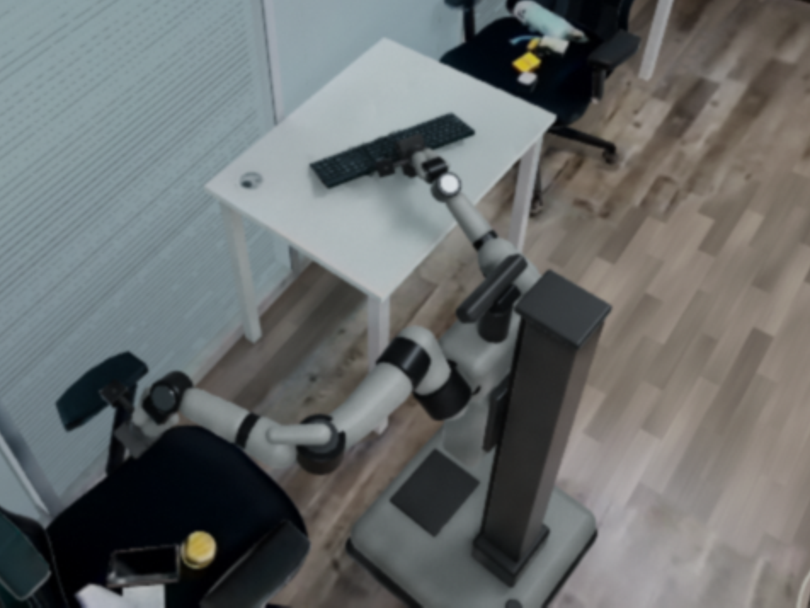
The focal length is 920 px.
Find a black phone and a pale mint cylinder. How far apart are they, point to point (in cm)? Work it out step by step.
Black phone: at (125, 571), depth ~ 209.7 cm
Pale mint cylinder: at (530, 17), depth ~ 333.6 cm
Gap in the image plane ~ 195.3 cm
Depth gap = 333.6 - 209.7 = 123.9 cm
Distance = sqrt(gap in the image plane**2 + depth gap**2) = sqrt(195.3**2 + 123.9**2) = 231.3 cm
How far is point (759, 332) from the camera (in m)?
2.937
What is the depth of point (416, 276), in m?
3.190
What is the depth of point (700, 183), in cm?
338.0
